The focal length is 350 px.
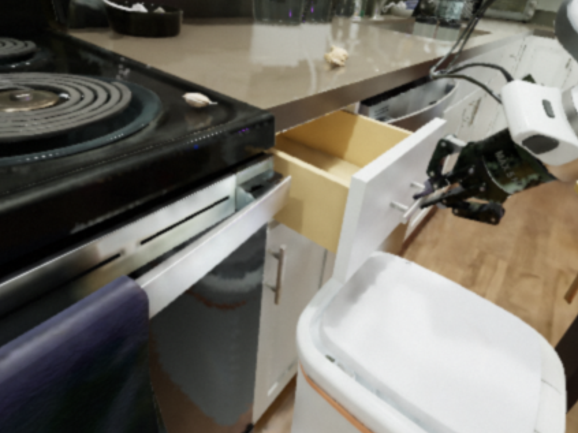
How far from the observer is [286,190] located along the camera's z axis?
41.6 cm

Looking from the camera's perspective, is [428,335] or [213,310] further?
[428,335]

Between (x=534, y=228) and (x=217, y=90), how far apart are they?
2.030 meters

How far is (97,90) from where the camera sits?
387mm

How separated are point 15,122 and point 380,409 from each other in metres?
0.518

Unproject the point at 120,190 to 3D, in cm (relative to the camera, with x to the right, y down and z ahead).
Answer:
(-13.0, -2.2, 28.5)

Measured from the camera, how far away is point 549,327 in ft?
4.391

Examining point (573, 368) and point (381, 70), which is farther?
point (573, 368)

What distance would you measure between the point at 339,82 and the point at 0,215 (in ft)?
1.504

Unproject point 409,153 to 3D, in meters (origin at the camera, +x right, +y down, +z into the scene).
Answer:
(0.166, -0.087, 0.465)

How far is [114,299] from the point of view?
25.4cm

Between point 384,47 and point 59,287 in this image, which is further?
point 384,47

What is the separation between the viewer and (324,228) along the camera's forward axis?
482mm

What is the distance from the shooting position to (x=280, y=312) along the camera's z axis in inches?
29.98

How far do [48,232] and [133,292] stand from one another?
0.071m

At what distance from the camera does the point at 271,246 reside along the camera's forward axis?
0.590 metres

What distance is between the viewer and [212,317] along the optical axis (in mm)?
483

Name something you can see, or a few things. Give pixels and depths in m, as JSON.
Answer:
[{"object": "black dish", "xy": [137, 25], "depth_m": 0.650}]
